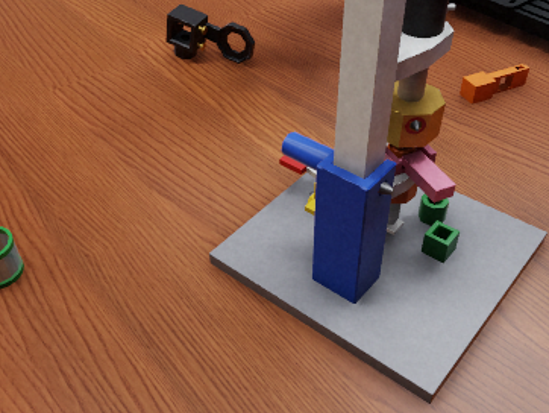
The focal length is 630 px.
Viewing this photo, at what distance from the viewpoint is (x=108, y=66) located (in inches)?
29.72

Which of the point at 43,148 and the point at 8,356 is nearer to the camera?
the point at 8,356

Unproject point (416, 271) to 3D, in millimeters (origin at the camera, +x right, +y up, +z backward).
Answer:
(109, -50, -492)

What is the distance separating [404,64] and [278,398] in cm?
23.1

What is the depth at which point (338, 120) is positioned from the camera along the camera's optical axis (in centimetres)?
38.9

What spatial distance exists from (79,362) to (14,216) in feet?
0.59

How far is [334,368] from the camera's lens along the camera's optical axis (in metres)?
0.44

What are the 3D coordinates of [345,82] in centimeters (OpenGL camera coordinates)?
(4.1, 7.2, -36.9)

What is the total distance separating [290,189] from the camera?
565mm

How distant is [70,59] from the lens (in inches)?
30.21

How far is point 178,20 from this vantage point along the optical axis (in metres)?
0.72

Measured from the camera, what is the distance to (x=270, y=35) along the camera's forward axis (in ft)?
2.64

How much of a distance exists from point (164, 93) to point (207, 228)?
227 mm

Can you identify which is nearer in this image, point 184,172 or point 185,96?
point 184,172

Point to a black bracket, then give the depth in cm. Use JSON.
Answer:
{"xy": [181, 43], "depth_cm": 74.3}

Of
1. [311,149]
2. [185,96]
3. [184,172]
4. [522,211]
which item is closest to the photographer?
[311,149]

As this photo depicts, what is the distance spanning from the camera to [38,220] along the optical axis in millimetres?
556

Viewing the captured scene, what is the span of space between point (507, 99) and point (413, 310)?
330 mm
